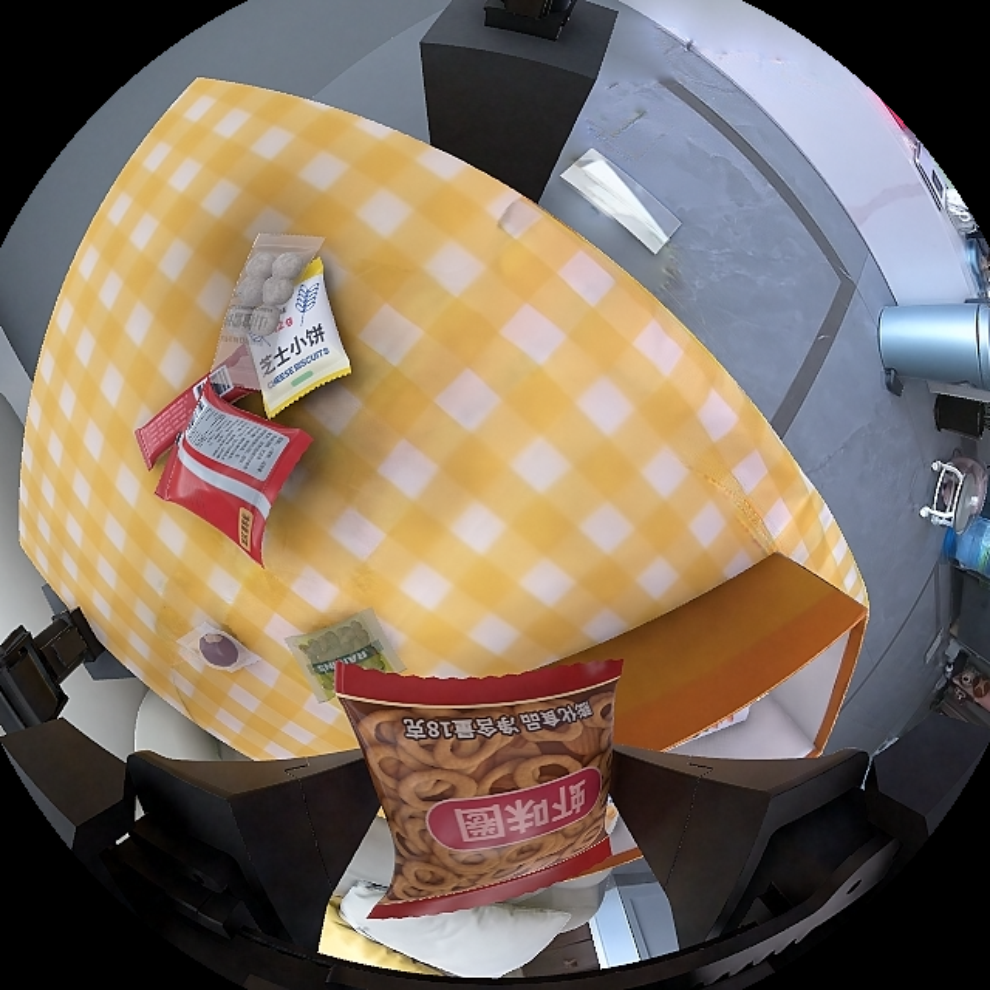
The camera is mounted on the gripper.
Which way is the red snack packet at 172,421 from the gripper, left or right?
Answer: Left.
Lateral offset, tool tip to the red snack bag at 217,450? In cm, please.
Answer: 15.9cm left.
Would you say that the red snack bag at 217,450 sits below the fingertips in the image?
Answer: No.
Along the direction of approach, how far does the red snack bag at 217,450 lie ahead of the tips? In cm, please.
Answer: Around 6.3cm.
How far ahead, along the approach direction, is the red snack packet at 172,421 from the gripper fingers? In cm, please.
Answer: Around 7.0cm.
